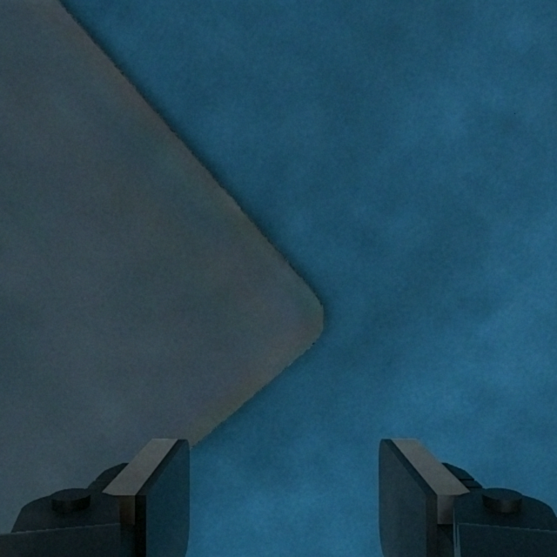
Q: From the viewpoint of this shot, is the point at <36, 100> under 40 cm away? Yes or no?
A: yes
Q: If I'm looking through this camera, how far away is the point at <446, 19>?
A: 17.2 cm
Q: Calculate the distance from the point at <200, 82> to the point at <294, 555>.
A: 15.2 cm
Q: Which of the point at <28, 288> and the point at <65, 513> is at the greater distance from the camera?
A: the point at <28, 288>
